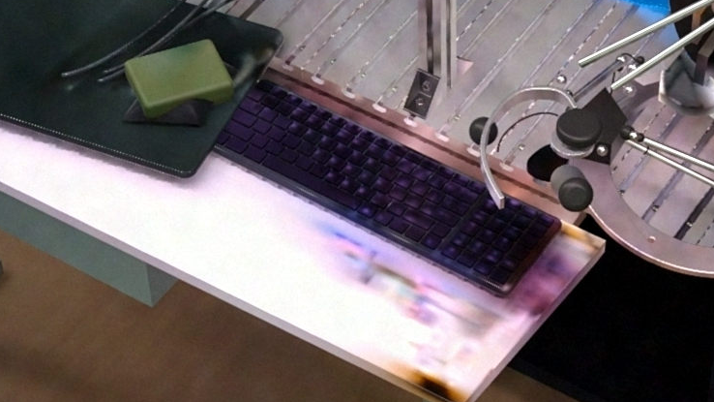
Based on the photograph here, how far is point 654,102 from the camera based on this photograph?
237.8 centimetres

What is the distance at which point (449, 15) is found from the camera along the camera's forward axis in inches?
91.20

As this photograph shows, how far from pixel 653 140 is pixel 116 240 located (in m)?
0.56

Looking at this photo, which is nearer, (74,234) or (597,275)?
(74,234)

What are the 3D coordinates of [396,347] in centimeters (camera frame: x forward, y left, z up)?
(218.5, -3.8, -14.3)

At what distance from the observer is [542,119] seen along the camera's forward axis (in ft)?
7.82

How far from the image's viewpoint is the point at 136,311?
3152 millimetres

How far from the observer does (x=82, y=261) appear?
2434 millimetres

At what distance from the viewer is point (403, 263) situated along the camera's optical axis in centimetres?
225.6

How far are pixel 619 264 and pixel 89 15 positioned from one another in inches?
35.42

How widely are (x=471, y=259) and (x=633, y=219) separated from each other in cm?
17.3

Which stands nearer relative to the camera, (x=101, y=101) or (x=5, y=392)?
(x=101, y=101)

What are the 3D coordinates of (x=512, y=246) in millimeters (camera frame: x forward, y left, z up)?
(2245, -157, -46)

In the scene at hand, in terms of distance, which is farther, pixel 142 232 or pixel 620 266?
pixel 620 266

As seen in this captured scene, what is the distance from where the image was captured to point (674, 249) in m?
2.23

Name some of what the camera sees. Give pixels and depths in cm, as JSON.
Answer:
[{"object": "olive-green block", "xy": [179, 99], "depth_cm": 234.9}, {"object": "keyboard", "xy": [295, 161], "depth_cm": 233.0}]

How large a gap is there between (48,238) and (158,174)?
0.580 feet

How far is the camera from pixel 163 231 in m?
2.29
